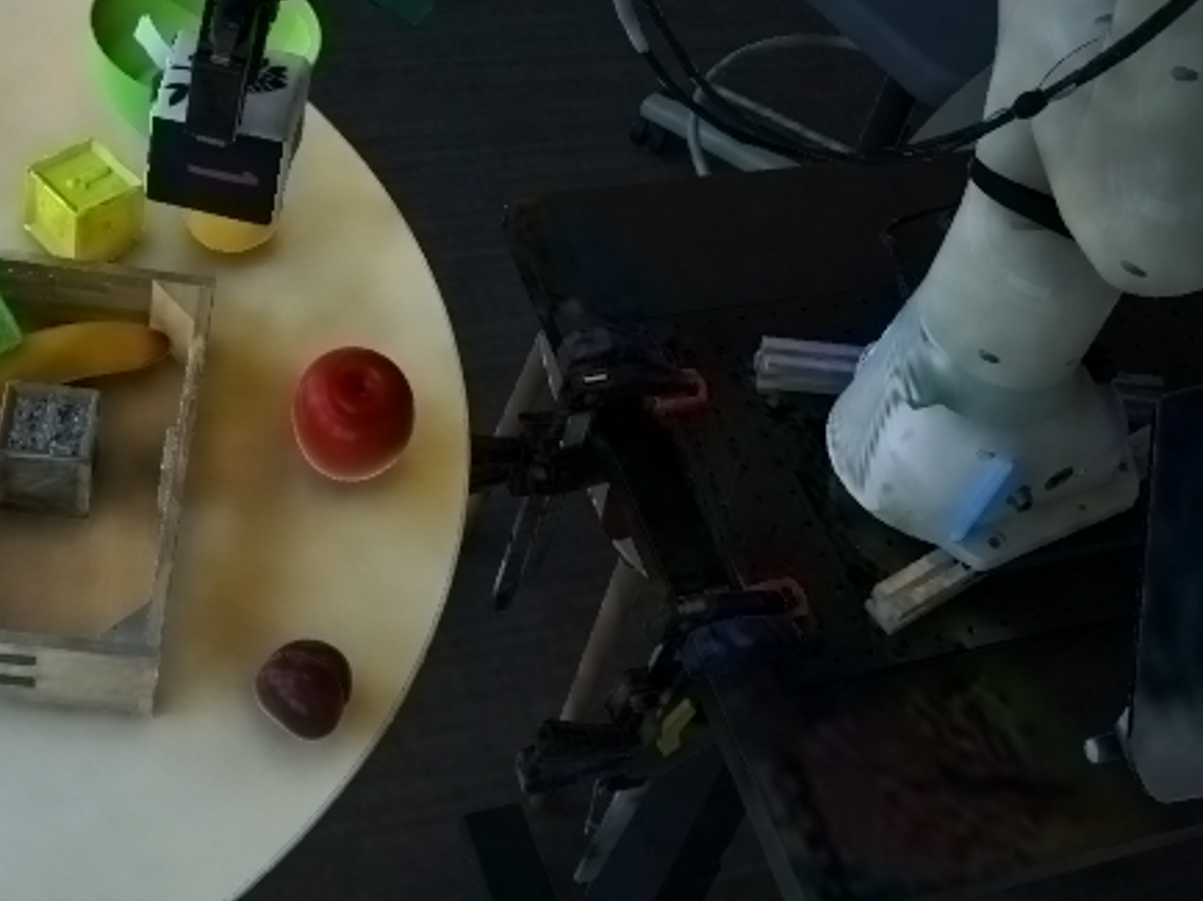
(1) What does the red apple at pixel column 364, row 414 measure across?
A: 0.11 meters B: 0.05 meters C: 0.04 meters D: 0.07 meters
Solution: D
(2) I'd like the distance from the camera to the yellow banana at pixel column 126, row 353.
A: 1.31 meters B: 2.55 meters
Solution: A
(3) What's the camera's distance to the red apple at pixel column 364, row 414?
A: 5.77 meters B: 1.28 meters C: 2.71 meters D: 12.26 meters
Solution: B
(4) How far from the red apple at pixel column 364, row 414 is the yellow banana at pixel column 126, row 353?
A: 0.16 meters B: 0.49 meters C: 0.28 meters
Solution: A
